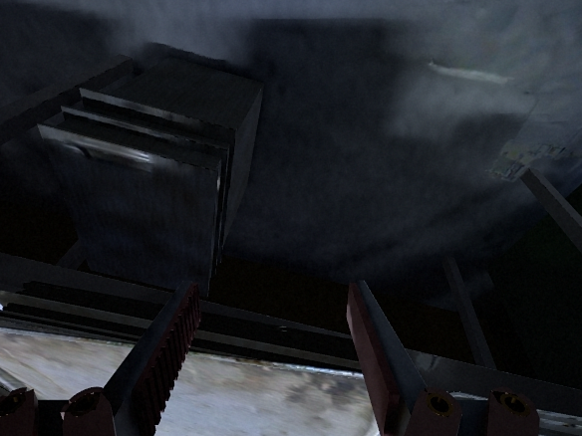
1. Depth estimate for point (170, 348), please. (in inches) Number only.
4.1
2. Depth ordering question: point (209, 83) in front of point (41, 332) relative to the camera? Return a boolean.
false
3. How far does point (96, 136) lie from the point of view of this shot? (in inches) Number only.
20.4
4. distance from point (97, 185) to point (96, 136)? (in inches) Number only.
4.4
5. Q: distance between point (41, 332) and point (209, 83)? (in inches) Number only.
31.2
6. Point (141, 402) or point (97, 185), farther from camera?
point (97, 185)
